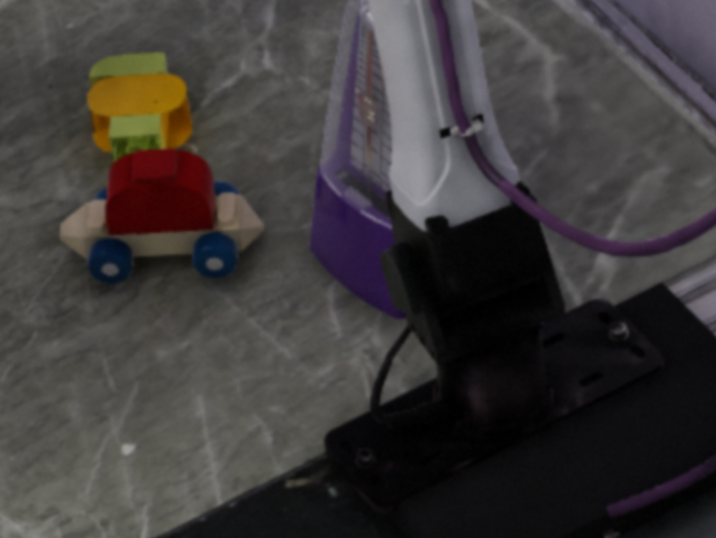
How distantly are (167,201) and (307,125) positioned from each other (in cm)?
15.6

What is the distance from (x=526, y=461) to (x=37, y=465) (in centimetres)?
29.5

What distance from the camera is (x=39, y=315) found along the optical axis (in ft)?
9.605

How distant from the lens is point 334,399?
2852 mm

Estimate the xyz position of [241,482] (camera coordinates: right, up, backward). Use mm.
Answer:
(-68, -125, -2808)

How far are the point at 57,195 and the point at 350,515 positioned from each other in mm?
348

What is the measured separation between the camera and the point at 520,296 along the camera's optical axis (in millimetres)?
2754

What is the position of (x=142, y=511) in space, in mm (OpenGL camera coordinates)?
(-126, -141, -2799)

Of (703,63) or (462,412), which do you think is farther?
(703,63)

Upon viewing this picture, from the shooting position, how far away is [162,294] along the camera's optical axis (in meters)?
2.931

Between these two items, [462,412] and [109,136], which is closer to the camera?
[462,412]

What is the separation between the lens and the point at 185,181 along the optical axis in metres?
2.905

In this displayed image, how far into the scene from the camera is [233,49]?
3.093 m

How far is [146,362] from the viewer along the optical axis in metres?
2.889

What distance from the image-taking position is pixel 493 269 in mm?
2716

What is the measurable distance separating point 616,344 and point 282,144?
30.8 centimetres
